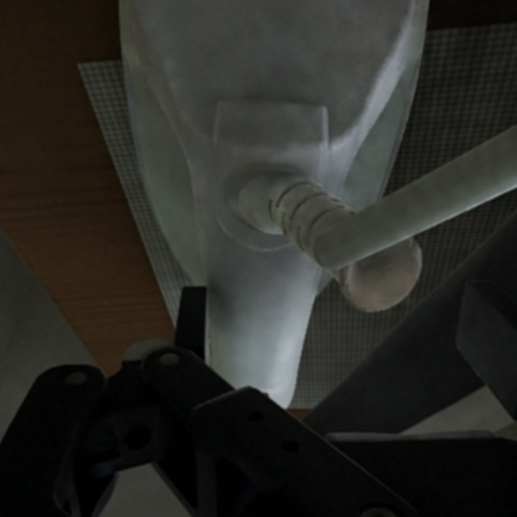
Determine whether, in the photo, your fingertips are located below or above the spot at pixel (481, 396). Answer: Above
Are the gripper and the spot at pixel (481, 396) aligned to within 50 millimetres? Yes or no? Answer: No
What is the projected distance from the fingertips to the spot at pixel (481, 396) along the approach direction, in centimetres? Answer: 1.9 centimetres
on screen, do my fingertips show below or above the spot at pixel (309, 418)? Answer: Above
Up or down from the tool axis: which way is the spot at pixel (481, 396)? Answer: Down
